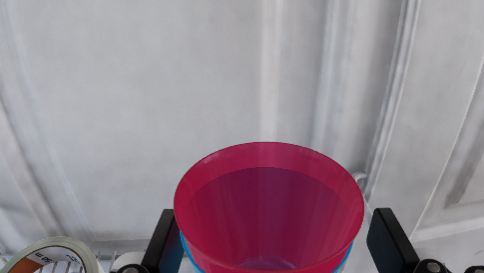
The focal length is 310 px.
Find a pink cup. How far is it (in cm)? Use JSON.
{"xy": [298, 227], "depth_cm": 17.4}
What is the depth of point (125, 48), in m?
0.135
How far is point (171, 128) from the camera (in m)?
0.169
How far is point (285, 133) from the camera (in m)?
0.188
